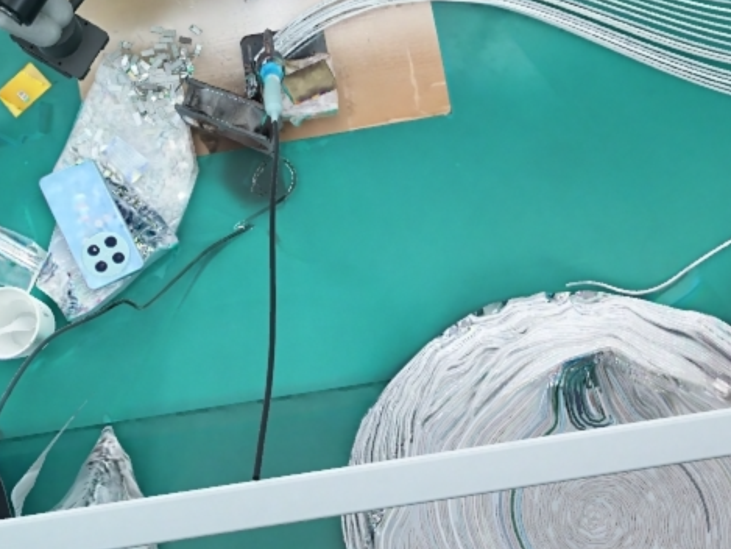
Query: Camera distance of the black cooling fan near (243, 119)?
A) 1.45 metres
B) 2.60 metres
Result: A)
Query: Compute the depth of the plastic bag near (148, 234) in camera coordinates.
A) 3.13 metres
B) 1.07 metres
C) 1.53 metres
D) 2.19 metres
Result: C)
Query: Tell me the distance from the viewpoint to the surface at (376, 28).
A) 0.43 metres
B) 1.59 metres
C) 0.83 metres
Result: B)
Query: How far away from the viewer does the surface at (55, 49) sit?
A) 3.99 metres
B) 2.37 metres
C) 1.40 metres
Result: C)
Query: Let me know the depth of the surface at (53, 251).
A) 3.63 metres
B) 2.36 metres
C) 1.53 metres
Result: C)
